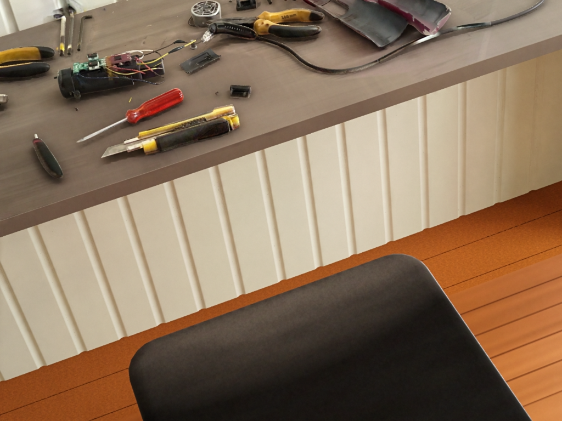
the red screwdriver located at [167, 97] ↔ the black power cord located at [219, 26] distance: 0.15 m.
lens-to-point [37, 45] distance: 1.49 m.
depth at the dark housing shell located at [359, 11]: 1.44 m.
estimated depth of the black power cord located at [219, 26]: 1.40 m.
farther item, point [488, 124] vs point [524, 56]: Point [488, 124].
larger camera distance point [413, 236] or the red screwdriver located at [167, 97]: Point [413, 236].
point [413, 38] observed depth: 1.38 m.
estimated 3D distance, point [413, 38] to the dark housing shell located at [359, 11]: 0.10 m.
